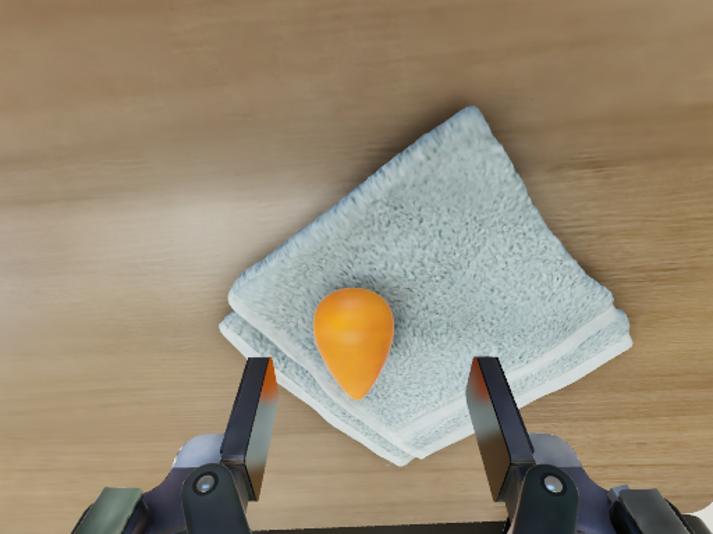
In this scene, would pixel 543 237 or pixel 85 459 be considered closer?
pixel 543 237

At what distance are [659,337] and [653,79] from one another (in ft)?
0.492

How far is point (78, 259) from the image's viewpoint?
0.231 meters

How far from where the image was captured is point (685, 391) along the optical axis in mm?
267

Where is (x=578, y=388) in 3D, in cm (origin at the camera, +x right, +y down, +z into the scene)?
(14.5, 7.9, 26.7)

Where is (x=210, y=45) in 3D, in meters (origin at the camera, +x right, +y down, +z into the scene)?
(-0.065, -0.099, 0.184)

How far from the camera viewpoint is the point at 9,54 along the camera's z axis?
0.612 feet

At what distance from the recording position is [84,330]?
25.3cm

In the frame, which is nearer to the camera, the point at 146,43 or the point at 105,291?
the point at 146,43

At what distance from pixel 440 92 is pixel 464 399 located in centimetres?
17.3

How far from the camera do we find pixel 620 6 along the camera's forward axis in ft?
0.574

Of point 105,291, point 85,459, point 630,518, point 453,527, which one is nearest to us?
point 630,518

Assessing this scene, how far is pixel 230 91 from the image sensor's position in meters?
0.192

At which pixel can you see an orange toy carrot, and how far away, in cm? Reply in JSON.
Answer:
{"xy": [354, 348], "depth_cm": 20.0}

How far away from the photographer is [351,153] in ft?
0.668

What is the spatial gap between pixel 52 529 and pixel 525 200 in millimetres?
442

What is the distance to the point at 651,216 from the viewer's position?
215 mm

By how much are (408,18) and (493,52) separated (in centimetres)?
4.1
